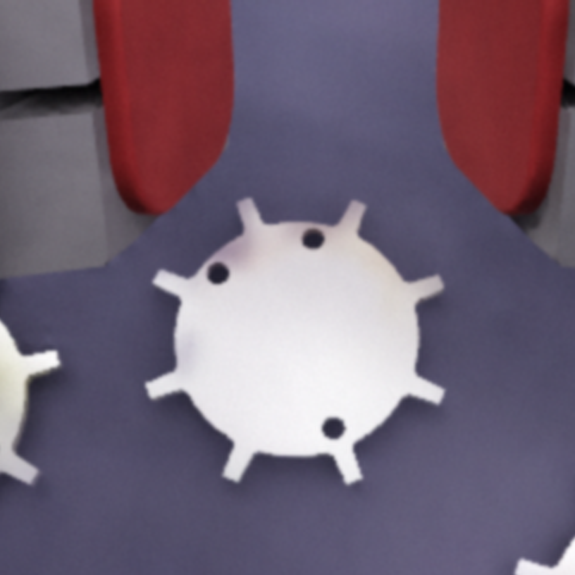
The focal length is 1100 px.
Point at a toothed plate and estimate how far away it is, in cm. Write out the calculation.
Position in the image: (347, 366)
Edge pixels: (176, 339), (417, 344)
Span in pixels = sqrt((417 - 176)^2 + (344 - 339)^2) = 241 px
True span ≈ 3.4 cm
Distance = focal length * true span / span in pixels = 1100 * 3.4 / 241 = 15.5 cm
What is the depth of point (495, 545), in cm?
15.1
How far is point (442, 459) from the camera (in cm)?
15.4
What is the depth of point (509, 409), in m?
0.16
